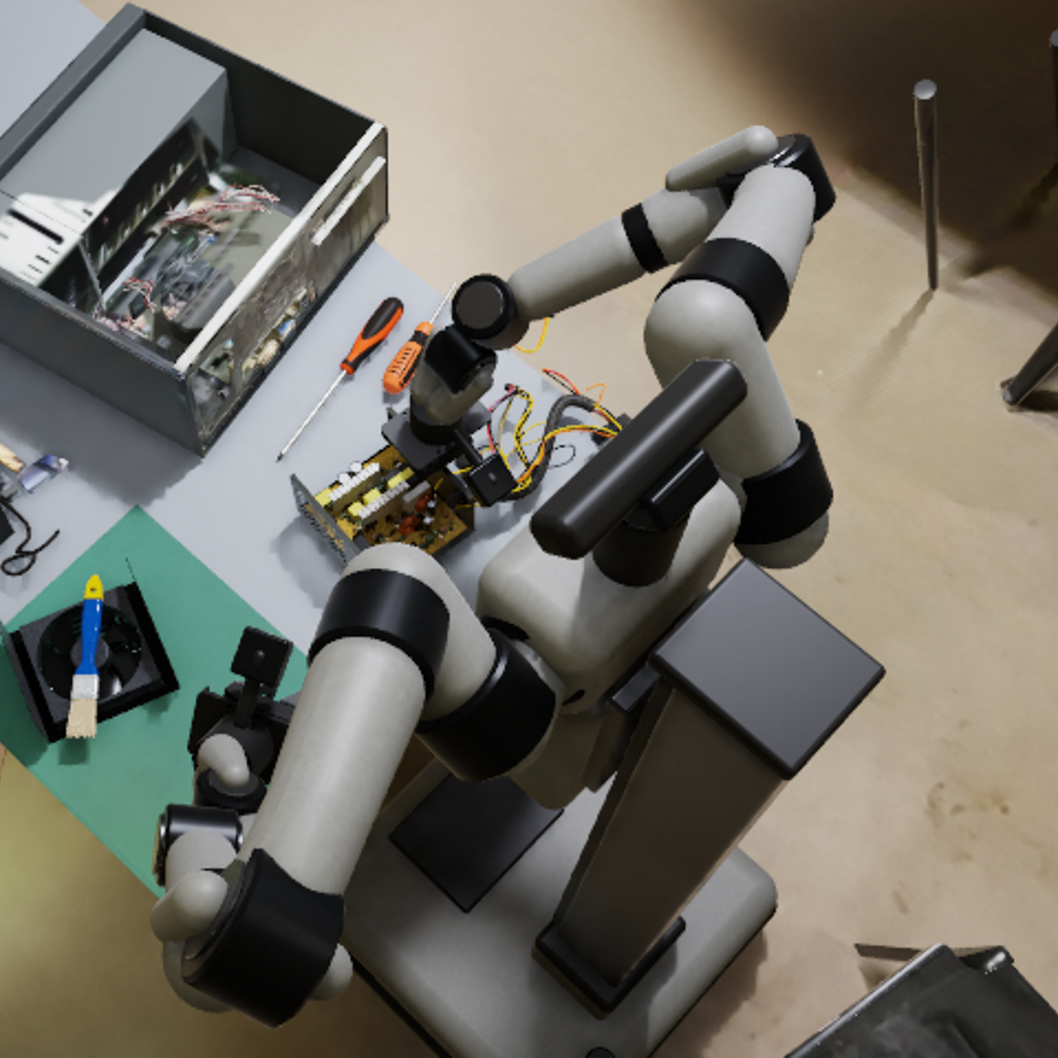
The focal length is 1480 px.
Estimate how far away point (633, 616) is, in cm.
105.6
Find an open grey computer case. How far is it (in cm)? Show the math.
Pixel: (146, 223)
Endpoints: (42, 365), (271, 70)
Size in the image = √((271 - 42)² + (365 - 70)²) = 373 px
True size ≈ 44.8 cm
Distance from the camera = focal length × true size / size in the image = 1480 × 44.8 / 373 = 177.8 cm
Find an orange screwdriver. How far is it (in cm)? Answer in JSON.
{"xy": [402, 366], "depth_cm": 173.7}
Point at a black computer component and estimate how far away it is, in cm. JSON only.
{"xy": [137, 673], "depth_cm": 157.8}
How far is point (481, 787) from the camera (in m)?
2.04
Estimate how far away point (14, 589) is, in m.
1.66
